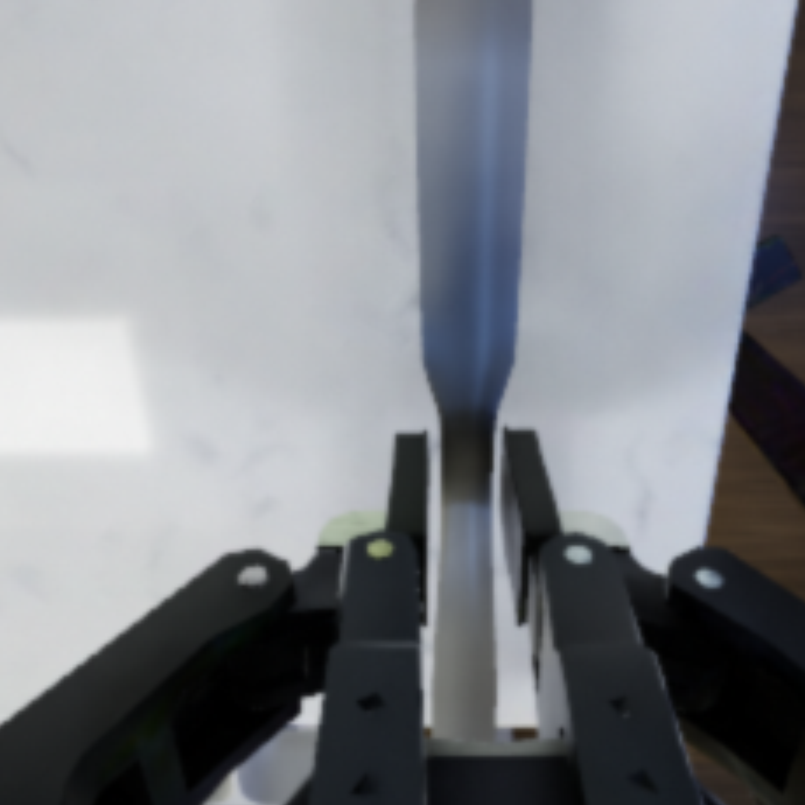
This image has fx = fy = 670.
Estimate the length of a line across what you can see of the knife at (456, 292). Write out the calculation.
Physical size: about 1.9 cm
Endpoints: (420, 292), (517, 292)
Size in the image = 517 - 420 = 97 px
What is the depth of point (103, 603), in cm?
19.8
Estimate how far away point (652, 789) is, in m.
0.066
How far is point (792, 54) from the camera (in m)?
0.967
